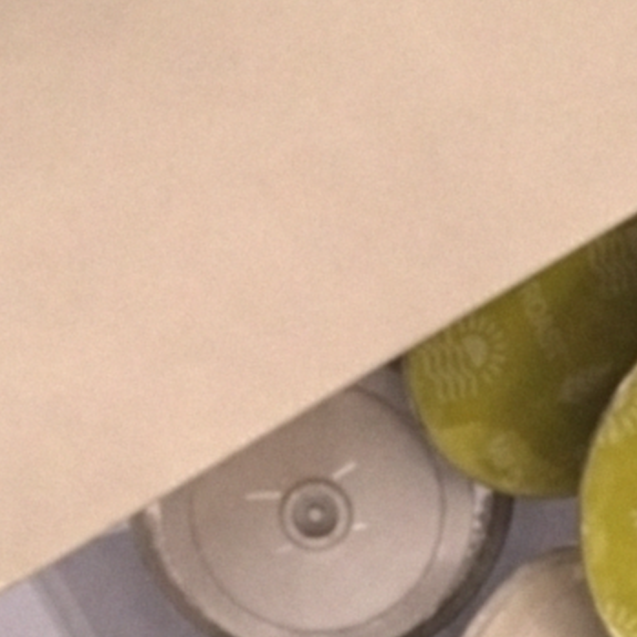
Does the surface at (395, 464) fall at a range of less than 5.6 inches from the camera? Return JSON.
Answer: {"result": false}
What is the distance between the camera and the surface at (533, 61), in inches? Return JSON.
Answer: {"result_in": 4.6}
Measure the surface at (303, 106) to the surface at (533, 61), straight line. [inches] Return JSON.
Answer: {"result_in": 0.6}
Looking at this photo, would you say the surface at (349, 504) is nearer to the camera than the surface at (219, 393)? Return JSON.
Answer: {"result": false}
